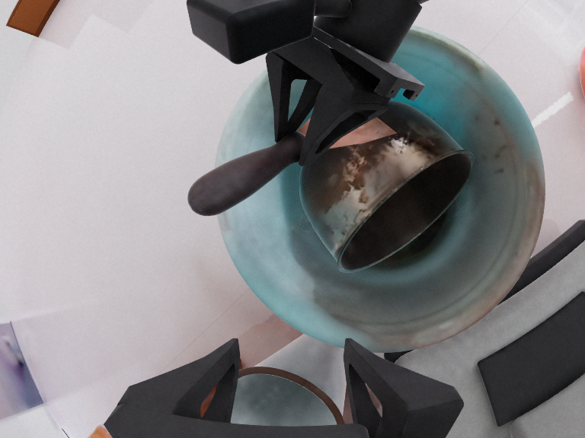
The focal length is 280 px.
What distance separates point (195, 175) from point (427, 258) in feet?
1.935

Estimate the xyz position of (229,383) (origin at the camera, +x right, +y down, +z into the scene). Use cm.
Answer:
(-3.0, 7.9, 11.4)

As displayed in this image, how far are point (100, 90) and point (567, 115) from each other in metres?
1.586

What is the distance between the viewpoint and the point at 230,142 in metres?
0.300

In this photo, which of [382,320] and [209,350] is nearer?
[382,320]

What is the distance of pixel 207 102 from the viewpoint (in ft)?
2.259

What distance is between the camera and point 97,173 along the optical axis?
0.888 metres

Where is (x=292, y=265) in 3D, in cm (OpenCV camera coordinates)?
(-0.1, 6.2, 36.4)

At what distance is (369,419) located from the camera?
0.098 m

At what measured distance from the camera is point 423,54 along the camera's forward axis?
246 mm

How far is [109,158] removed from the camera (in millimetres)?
856

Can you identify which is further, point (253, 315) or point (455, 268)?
point (253, 315)

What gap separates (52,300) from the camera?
111.7cm

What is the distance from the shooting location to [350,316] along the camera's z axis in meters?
0.300

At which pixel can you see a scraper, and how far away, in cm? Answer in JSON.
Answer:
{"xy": [225, 179], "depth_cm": 18.3}

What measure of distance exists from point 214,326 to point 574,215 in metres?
0.921

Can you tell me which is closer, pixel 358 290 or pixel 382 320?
pixel 382 320

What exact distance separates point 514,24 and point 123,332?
1.546 metres
